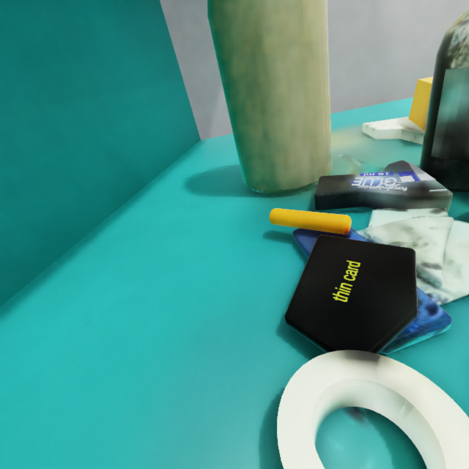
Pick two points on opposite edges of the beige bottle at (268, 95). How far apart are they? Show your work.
Actual size ≈ 8.9 cm
Endpoints: (225, 97), (329, 94)
Size in pixels = √((329 - 225)² + (97 - 94)²) = 104 px
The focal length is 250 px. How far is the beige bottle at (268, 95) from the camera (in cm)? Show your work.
Distance = focal length × actual size / size in pixels = 250 × 8.9 / 104 = 21.4 cm
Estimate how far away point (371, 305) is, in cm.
10.8
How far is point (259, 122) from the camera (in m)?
0.213
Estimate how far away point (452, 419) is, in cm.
6.8
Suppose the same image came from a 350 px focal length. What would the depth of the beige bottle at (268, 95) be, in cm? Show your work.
Distance = focal length × actual size / size in pixels = 350 × 8.9 / 104 = 30.0 cm
